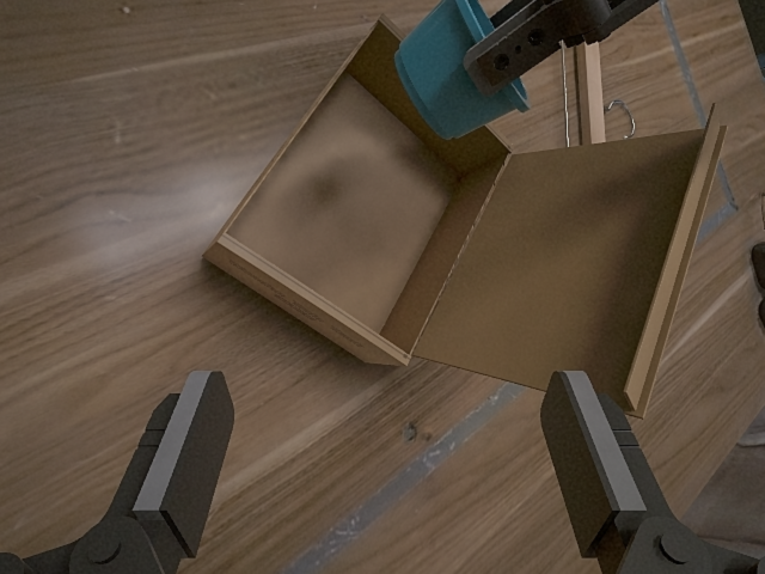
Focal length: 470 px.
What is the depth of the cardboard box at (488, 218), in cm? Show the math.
Physical size ≈ 28.4 cm
Endpoints: (271, 160), (687, 272)
Size in the image = √((687 − 271)² + (272 − 160)²) = 431 px
Distance from the camera = focal length × physical size / size in the image = 470 × 28.4 / 431 = 31.0 cm
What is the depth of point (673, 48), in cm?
64.8
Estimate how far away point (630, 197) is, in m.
0.292
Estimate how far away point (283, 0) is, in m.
0.376
